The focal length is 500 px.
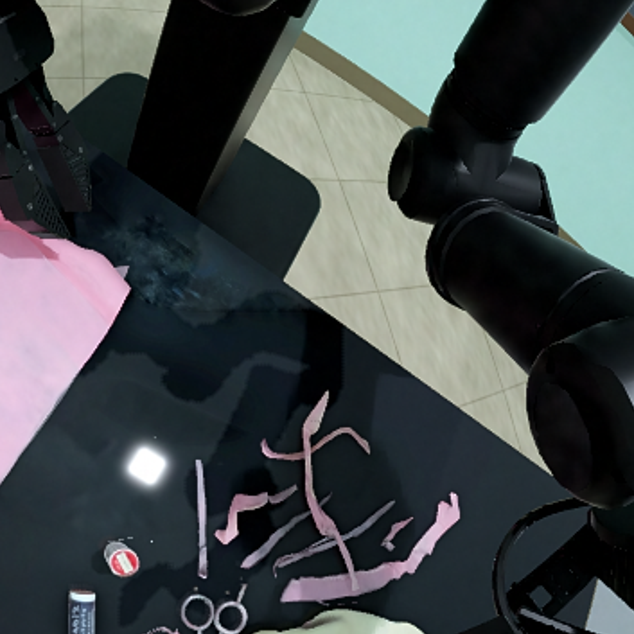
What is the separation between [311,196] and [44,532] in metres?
0.897

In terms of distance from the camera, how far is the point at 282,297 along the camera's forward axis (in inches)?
19.36

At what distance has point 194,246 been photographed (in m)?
0.466

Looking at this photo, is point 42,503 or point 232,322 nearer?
point 42,503

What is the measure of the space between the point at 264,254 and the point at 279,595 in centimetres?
68.9

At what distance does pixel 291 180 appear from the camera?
1.067 meters

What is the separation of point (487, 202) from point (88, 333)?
0.330 meters

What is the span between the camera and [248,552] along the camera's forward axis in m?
0.388

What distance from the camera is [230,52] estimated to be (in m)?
0.542

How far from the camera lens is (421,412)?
520 mm

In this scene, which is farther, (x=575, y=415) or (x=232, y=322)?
(x=232, y=322)

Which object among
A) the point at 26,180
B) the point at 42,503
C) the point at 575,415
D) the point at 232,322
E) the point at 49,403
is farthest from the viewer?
the point at 232,322

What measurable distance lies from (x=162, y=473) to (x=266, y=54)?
47.6cm

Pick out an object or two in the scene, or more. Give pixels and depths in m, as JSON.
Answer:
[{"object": "pink fabric offcut", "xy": [306, 591], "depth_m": 0.395}]

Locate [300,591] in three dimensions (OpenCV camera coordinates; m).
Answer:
(-0.006, 0.242, 0.393)

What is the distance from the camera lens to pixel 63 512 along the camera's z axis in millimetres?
330

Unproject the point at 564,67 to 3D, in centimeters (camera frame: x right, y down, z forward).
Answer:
(17.0, -15.6, 27.2)

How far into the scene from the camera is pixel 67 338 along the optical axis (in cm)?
37.3
